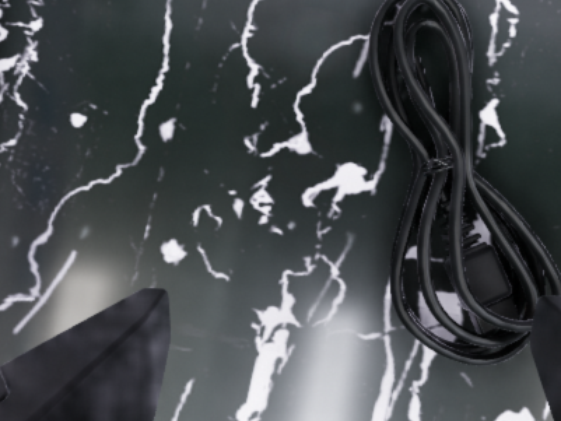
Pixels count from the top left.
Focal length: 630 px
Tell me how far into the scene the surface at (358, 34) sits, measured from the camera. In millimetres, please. 192 millimetres.
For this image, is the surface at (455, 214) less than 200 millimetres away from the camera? Yes.
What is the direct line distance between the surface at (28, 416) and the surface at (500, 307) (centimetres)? 14.1 centimetres.
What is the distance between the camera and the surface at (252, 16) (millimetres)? 194 millimetres.
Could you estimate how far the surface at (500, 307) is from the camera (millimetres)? 174 millimetres.
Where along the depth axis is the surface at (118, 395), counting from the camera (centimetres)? 8.3 centimetres.
